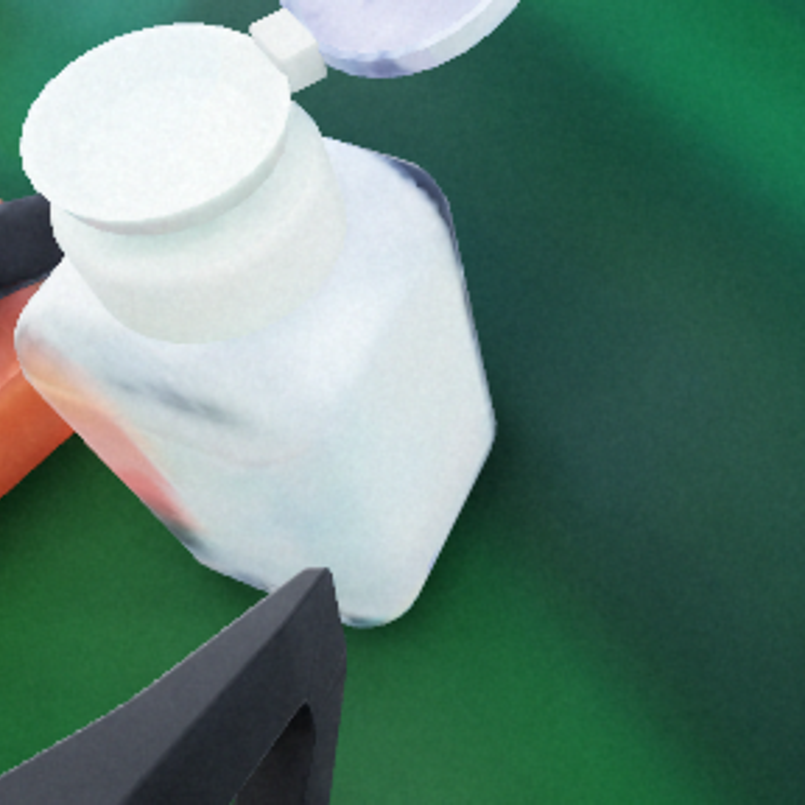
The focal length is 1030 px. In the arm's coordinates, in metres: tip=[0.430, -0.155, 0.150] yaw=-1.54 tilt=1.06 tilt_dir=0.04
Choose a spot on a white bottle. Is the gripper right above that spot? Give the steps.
White bottle: pixel (278, 426)
Going straight down, the gripper lands at: (609, 778)
Gap right in the image ~ -0.046 m
Gap up in the image ~ 0.034 m
Image right, in the arm's axes = (cos(yaw), sin(yaw)) = (cos(-1.54), sin(-1.54)) = (0.031, -1.000)
Image up, in the arm's axes = (-sin(yaw), cos(yaw)) = (1.000, 0.031)
Move = gap right * image right + gap up * image up = -0.046 * (0.031, -1.000) + 0.034 * (1.000, 0.031) = (0.033, 0.047) m
New position = tip + move = (0.430, -0.155) + (0.033, 0.047) = (0.463, -0.108) m
Length of the move = sqrt(0.033**2 + 0.047**2) = 0.057 m
Lined up (within 0.02 m)? 0.057 >= 0.02, so no
